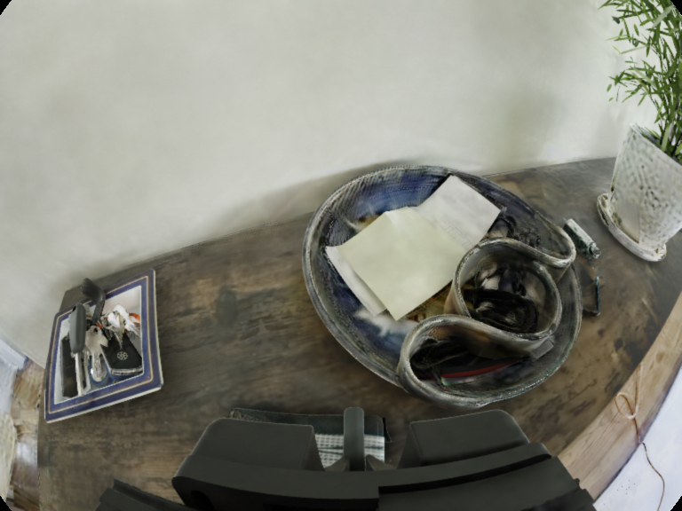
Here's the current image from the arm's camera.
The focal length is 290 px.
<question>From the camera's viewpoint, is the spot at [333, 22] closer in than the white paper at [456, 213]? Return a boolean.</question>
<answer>True</answer>
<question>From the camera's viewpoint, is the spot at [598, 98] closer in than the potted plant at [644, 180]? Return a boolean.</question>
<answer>False</answer>
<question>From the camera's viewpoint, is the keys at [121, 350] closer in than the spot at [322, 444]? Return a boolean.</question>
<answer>False</answer>
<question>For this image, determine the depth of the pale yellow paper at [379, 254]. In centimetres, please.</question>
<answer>Close to 27.0cm.</answer>
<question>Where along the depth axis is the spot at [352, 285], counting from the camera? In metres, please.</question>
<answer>Roughly 0.252m from the viewpoint.</answer>
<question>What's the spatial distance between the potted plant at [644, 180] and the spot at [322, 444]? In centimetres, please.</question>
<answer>My estimate is 49.0cm.</answer>
